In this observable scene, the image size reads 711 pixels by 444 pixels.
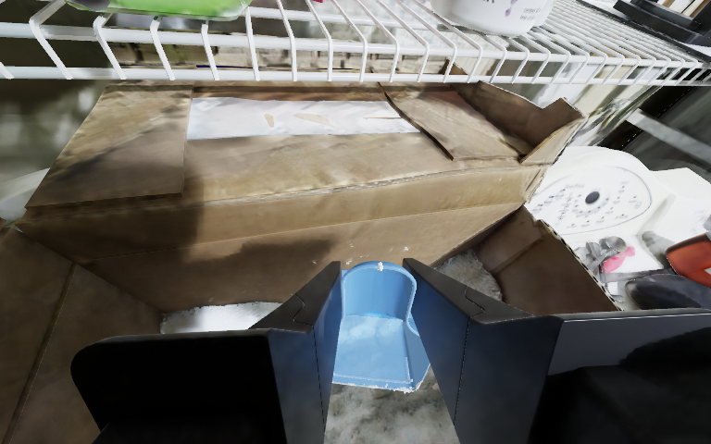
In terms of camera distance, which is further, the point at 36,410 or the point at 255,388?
the point at 36,410

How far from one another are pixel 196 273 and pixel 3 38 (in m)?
0.50

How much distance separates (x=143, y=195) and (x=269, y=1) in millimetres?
427

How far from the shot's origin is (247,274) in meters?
0.18

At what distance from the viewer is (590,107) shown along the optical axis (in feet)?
2.57

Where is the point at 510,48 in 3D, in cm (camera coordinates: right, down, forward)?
(34.4, -38.5, 55.1)

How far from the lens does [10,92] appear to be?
1.246 ft

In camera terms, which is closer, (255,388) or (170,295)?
(255,388)

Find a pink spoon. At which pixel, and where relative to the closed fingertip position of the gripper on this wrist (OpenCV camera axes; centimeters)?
(616, 260), offset (51.1, 5.4, 38.1)

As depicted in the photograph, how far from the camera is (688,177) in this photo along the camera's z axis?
24.00 inches

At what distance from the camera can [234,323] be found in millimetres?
218

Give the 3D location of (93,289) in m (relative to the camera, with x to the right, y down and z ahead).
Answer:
(-0.133, 0.035, 0.127)

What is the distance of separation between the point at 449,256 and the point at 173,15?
0.28 metres

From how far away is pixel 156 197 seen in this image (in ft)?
0.36

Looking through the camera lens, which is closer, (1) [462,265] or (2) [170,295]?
(2) [170,295]

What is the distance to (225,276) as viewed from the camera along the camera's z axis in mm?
169

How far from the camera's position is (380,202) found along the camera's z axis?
0.489 feet

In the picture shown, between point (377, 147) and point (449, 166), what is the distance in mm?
46
